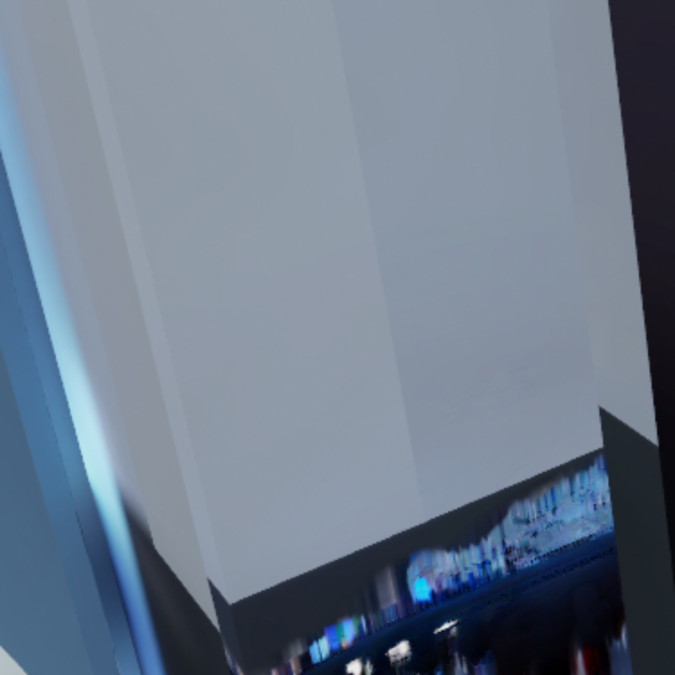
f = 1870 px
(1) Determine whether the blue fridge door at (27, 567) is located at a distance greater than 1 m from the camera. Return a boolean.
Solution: true
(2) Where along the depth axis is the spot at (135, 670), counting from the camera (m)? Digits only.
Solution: 2.40
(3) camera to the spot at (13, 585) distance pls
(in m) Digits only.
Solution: 2.54
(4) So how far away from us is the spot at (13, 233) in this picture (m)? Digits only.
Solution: 2.11
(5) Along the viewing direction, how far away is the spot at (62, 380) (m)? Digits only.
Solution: 2.20
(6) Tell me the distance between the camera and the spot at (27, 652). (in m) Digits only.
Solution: 2.62
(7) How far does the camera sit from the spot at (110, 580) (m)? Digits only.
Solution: 2.33
